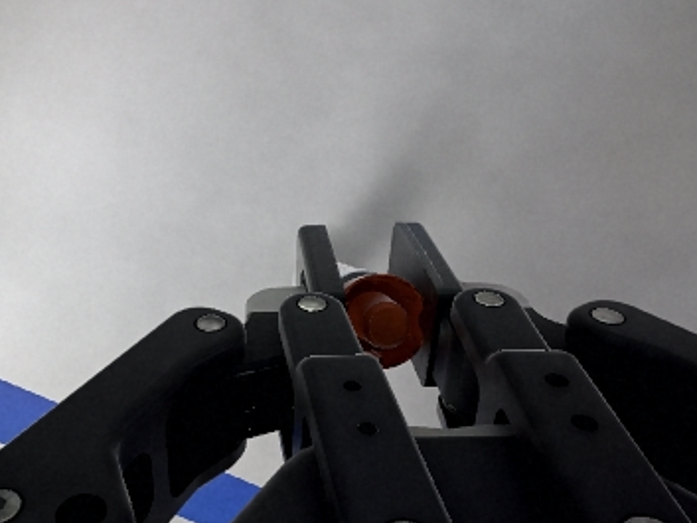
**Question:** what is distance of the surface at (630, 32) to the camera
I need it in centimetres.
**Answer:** ~27.8 cm

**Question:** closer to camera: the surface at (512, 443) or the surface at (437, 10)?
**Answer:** The surface at (512, 443)

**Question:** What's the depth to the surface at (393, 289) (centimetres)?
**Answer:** ~15.4 cm

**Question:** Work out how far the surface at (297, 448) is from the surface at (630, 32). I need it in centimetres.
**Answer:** ~23.2 cm

